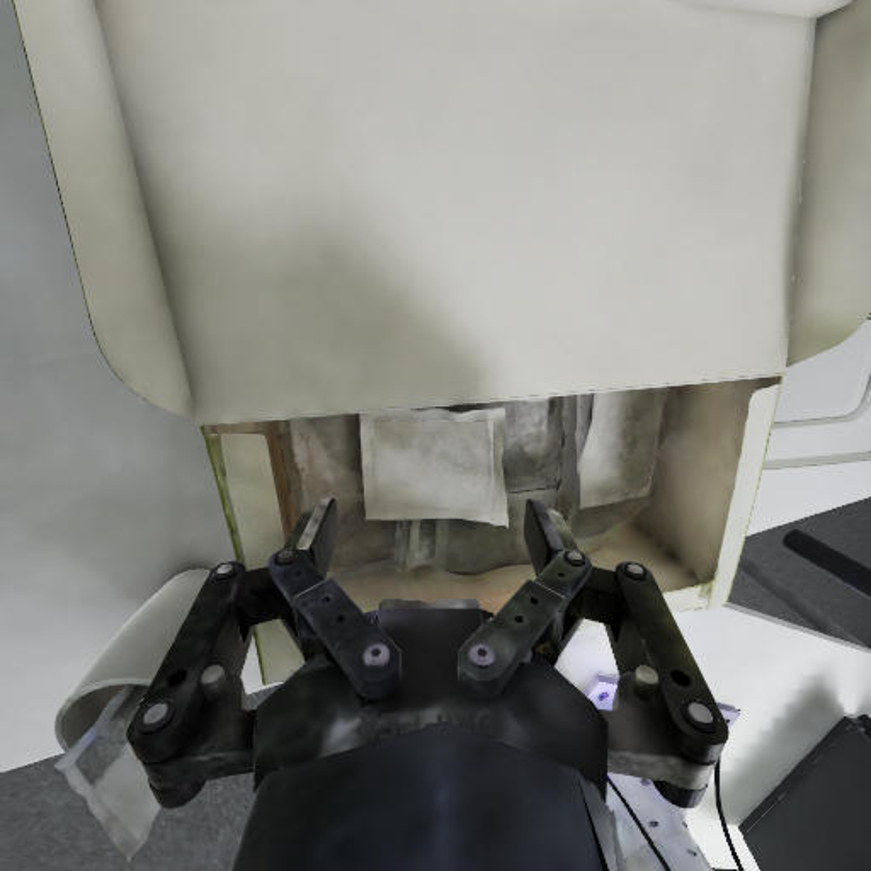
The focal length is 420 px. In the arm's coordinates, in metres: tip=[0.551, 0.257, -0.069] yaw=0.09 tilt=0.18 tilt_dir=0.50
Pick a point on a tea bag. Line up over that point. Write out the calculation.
Tea bag: pixel (417, 468)
Where the gripper would land: (426, 480)
Offset right in the picture ≈ -0.004 m
Offset up in the picture ≈ 0.006 m
Picture right, in the arm's axes = (cos(yaw), sin(yaw)) = (cos(0.09), sin(0.09)) = (0.996, 0.090)
Picture up, in the arm's axes = (-sin(yaw), cos(yaw)) = (-0.090, 0.996)
Move = offset right × picture right + offset up × picture up = -0.004 × (0.996, 0.090) + 0.006 × (-0.090, 0.996) = (-0.005, 0.006) m
New position = tip + move = (0.551, 0.257) + (-0.005, 0.006) = (0.546, 0.263) m
Length of the move = √((-0.005)² + 0.006²) = 0.008 m
Lined up already (within 0.02 m)? 0.008 < 0.02, so yes
